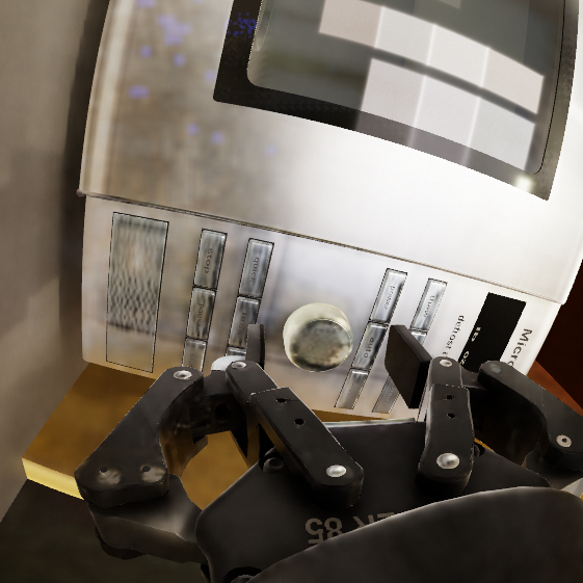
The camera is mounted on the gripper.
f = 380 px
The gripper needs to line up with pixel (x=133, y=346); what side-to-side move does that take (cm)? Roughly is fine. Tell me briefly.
Best guess: 9 cm left.
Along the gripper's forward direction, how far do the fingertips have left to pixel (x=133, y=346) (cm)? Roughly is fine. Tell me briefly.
1 cm or so.
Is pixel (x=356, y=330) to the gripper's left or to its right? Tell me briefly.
Right!
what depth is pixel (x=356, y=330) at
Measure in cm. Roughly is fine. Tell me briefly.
Estimated at 17 cm.
